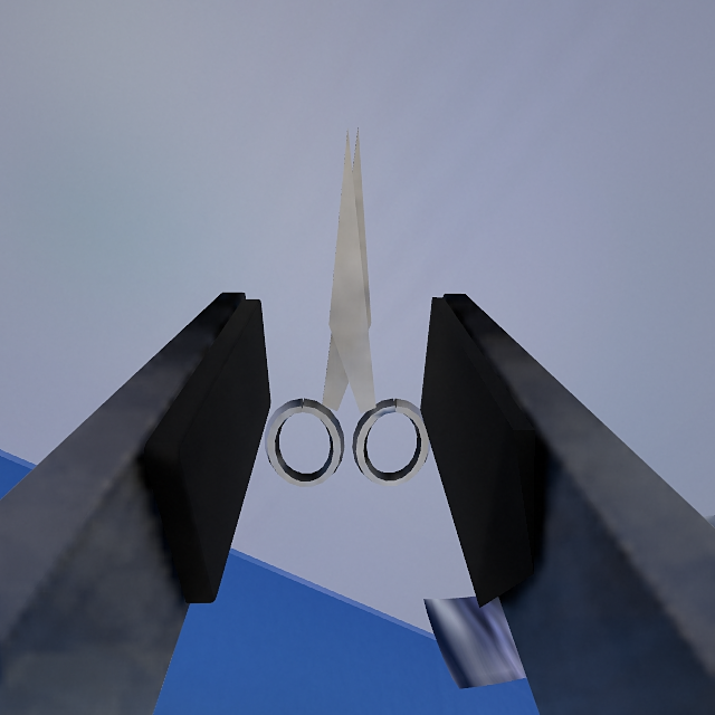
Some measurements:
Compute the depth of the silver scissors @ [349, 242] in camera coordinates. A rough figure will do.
Approximately 8 cm.
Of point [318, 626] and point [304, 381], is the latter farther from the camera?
No
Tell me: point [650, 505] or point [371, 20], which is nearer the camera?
Point [650, 505], by the look of it.
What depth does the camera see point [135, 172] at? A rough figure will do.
Approximately 8 cm.
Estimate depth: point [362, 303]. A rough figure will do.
About 9 cm from the camera.
